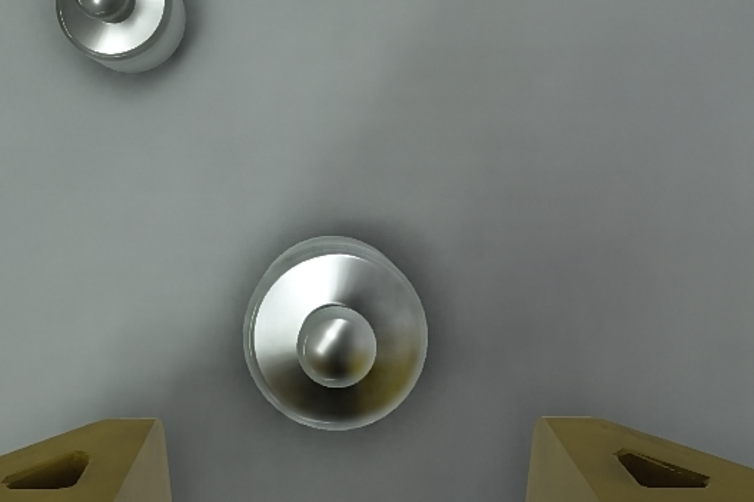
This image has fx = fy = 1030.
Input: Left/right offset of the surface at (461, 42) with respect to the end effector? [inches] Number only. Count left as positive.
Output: -0.6
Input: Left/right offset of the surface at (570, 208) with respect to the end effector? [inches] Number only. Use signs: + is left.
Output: -1.1
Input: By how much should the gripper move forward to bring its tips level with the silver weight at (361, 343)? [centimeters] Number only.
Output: 1.2
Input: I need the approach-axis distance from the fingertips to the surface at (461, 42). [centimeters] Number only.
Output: 5.3
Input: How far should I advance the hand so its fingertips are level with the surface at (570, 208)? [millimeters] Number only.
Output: 42
